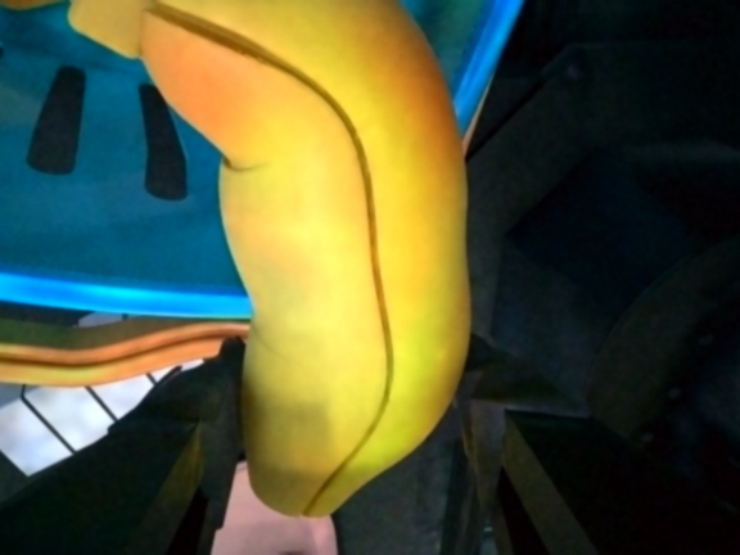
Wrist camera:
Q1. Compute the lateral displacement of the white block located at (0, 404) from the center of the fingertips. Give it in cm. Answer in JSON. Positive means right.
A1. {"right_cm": -14.3}

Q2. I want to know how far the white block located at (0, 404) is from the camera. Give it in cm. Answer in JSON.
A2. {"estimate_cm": 27.5}

